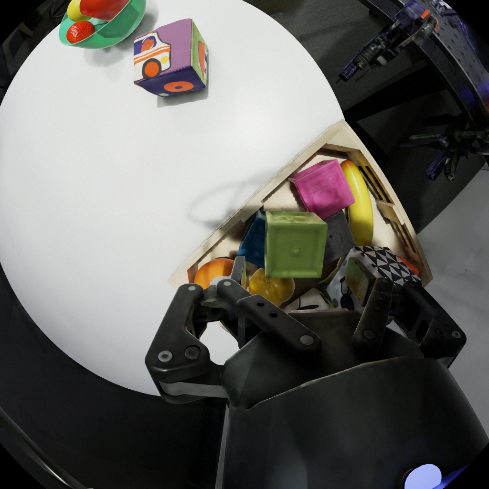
From the wrist camera view, how far is the green bowl near (122, 31) from the fingertips?

about 15.2 in

How far does the multicoloured toy cube near (180, 65) sit to either side of the jaws?

4.3 in left

Could you tell me how far to the left or right the pink cube near (325, 196) is from the fingers?

1.8 in right

Relative to the fingertips, is pixel (381, 63) or the light green cube near (291, 233) nearer?

the light green cube near (291, 233)

